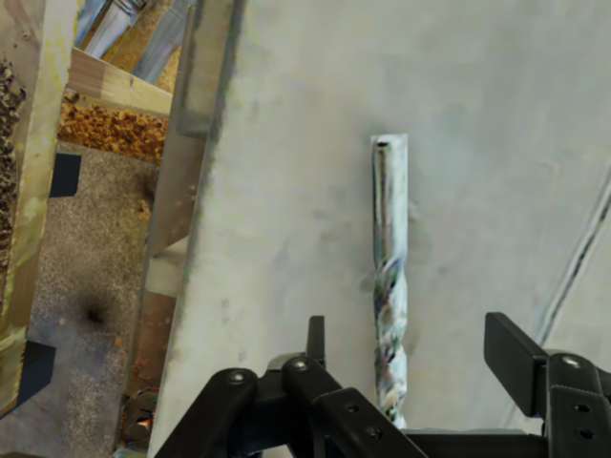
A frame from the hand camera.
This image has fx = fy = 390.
<question>is pixel (42,378) nearer to camera compared to pixel (373,237)
(yes/no)</question>
<answer>no</answer>
<question>What's the as-the-crow-flies distance from pixel (125,454) to pixel (9,175) in centimetres? No need to be exact.</question>
<answer>Approximately 26 cm.</answer>
<question>Between pixel (125,454) and pixel (381,320), which is at greater depth?</question>
<answer>Pixel (125,454) is further away.</answer>
<question>How far back from the lens is pixel (190,422) in centimetres? No need to be exact.</question>
<answer>The depth is 9 cm.</answer>
